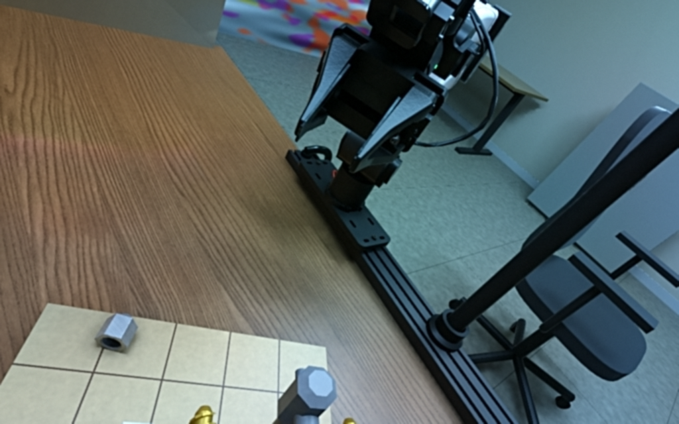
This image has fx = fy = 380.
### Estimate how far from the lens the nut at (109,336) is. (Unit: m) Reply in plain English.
The depth is 0.295 metres.

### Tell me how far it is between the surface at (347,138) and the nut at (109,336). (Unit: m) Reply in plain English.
It comes to 0.353 metres.

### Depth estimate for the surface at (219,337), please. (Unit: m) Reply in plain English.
Close to 0.357 metres.

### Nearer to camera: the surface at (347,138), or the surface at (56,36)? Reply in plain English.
The surface at (347,138).

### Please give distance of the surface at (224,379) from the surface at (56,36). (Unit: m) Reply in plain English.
Just about 0.688 metres.

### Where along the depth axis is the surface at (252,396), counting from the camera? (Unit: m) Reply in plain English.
The surface at (252,396) sits about 0.331 metres away.

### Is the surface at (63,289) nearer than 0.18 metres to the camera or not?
No.

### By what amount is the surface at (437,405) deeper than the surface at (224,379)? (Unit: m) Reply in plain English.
0.124 metres, approximately.

